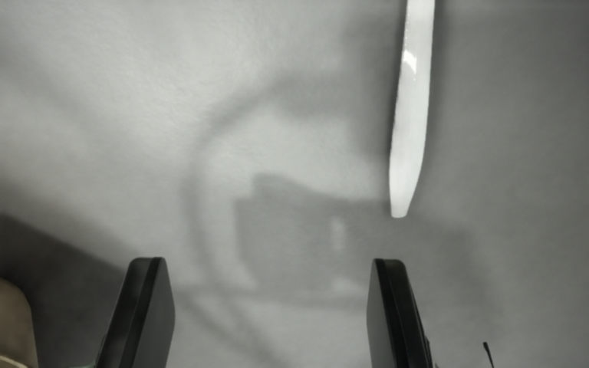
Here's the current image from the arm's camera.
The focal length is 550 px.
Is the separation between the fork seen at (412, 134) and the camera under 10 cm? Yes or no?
no

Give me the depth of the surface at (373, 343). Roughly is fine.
12 cm

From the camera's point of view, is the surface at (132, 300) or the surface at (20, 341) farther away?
the surface at (20, 341)

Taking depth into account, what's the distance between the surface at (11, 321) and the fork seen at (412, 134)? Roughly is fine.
13 cm

